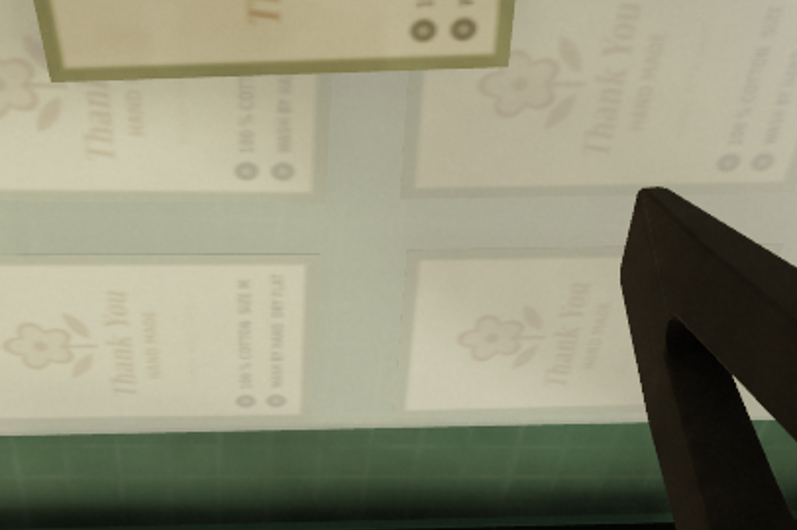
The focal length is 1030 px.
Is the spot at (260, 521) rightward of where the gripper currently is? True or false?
false
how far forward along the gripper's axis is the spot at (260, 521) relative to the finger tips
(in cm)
4.1
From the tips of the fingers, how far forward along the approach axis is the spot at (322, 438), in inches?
1.6
